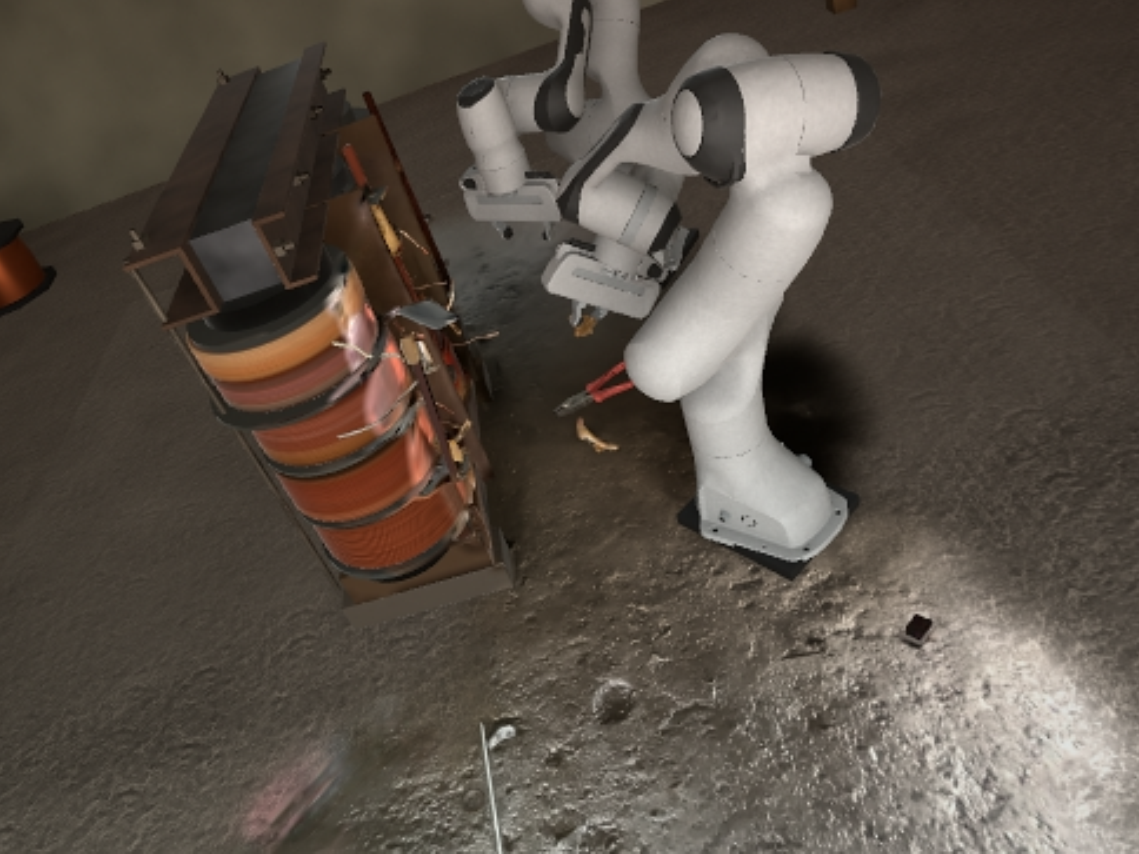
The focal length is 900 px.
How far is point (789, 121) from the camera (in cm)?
90.1
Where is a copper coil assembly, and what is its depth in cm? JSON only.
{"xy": [302, 307], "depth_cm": 107.3}
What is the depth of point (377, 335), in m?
1.17
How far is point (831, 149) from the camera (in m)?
0.95
